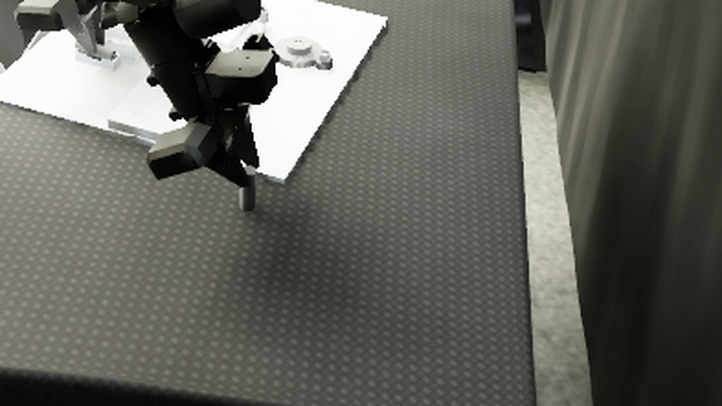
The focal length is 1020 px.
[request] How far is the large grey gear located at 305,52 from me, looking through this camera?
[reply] 1272 mm.
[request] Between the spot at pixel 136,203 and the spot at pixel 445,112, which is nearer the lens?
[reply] The spot at pixel 136,203.
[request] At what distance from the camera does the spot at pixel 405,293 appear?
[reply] 989 mm.
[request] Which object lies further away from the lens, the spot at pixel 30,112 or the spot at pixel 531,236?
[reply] The spot at pixel 531,236.
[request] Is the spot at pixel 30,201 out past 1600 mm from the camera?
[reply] No.
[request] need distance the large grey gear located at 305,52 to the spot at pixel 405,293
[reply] 409 mm.
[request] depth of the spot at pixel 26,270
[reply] 964 mm.
